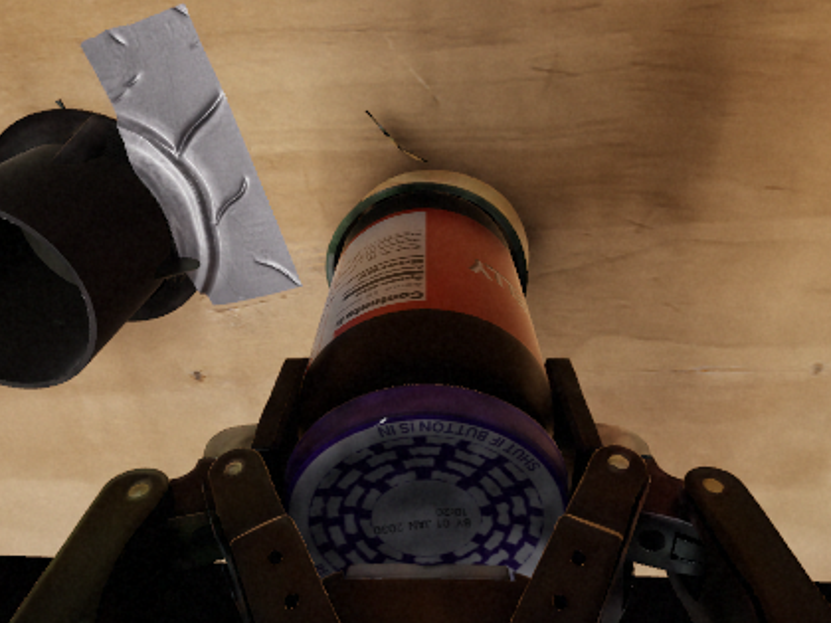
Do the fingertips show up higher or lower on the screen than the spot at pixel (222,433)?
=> higher
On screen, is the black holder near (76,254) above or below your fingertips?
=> above
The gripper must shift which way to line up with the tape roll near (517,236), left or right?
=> right
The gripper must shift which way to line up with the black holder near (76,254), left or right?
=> left
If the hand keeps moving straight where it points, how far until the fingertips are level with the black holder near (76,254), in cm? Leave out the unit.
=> 3.3
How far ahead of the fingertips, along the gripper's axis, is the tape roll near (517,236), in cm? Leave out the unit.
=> 5.6
